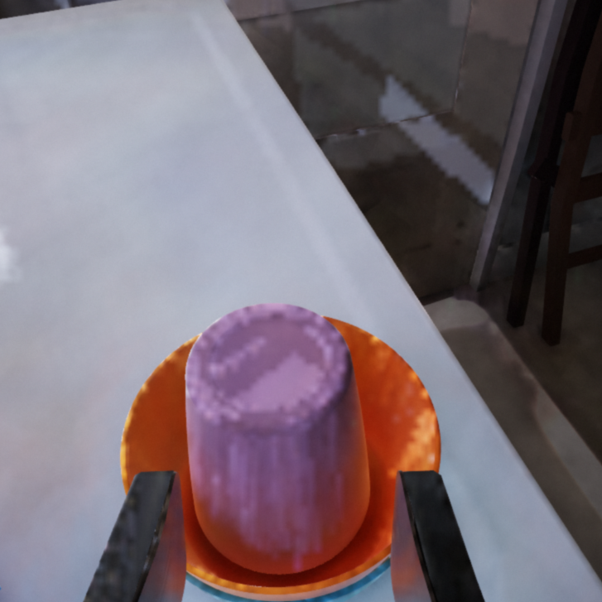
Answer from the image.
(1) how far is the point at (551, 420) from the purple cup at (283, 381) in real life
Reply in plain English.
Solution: The distance separating the purple cup at (283, 381) and the point at (551, 420) is roughly 1275mm.
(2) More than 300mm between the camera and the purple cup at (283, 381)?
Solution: No.
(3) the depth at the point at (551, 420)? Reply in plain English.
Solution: The camera is separated from the point at (551, 420) by 1342mm.
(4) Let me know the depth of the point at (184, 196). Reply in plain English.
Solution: The picture puts the point at (184, 196) at a depth of 446mm.
